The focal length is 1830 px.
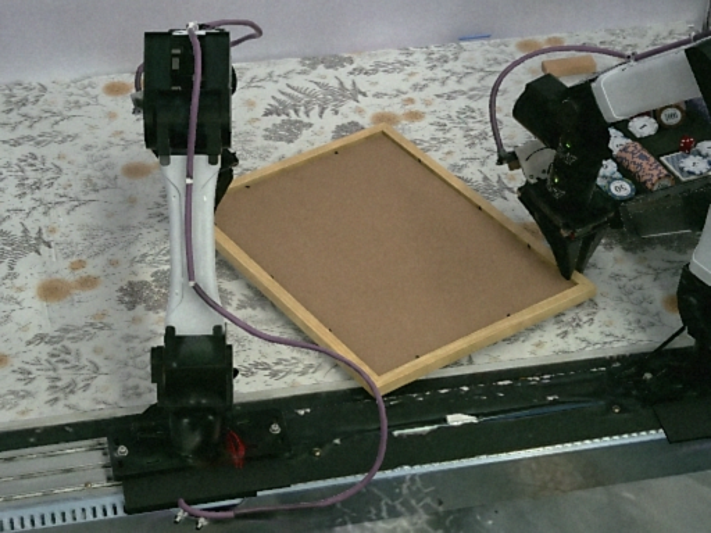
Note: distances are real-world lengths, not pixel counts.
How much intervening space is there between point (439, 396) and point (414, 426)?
6.0 cm

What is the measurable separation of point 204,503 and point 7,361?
1.097 ft

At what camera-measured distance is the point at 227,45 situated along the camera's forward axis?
1.931 m

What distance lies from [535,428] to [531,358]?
0.413 feet

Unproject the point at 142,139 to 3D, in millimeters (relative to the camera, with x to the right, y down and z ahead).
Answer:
(-293, -175, 2523)

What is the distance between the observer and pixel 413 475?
2.020m

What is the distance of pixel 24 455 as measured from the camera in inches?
80.51

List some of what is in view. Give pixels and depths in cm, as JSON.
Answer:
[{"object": "light brown block", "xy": [547, 67], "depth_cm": 265.1}, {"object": "brown backing board", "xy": [392, 294], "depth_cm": 223.7}, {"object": "loose poker chip", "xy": [695, 165], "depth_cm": 240.7}]

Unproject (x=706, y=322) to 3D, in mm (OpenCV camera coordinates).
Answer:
(395, 63, 2062)

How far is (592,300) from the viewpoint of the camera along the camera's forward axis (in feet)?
7.436

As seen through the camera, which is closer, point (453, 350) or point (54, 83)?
point (453, 350)

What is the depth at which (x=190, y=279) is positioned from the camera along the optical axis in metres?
1.938

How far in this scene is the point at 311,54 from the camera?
2.703m

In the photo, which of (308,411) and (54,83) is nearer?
(308,411)

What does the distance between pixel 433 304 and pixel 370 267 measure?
0.105 m

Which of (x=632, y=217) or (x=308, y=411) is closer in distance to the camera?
(x=308, y=411)

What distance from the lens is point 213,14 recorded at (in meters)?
2.625

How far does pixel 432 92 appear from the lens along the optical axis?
262.4cm
